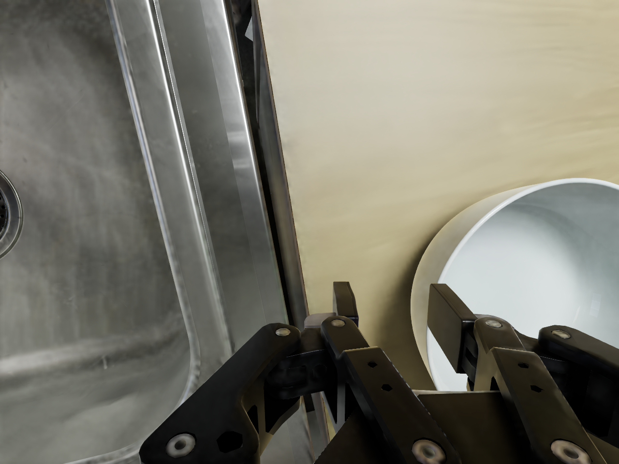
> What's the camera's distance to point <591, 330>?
0.282 meters.
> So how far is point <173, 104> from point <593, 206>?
0.289 meters.
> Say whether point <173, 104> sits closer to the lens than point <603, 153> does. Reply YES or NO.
YES.
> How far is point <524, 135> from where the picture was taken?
0.272 meters.
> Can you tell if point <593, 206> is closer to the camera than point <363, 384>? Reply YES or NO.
NO.
